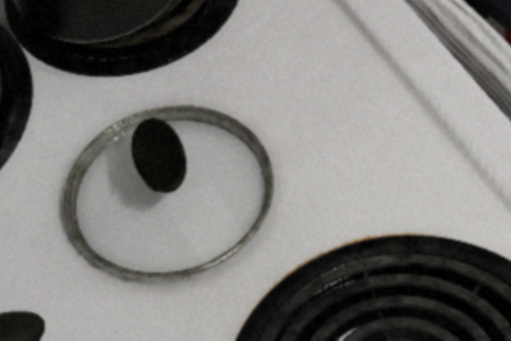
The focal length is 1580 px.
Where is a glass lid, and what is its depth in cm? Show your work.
Pixel: (134, 211)
Edges: (63, 192), (273, 192)
Size in the image = 273 - 63 = 210 px
True size ≈ 14.9 cm
Depth = focal length · true size / size in the image = 1580 · 14.9 / 210 = 112.1 cm
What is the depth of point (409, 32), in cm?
118.3
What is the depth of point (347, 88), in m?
1.162
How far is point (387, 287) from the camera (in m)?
1.066
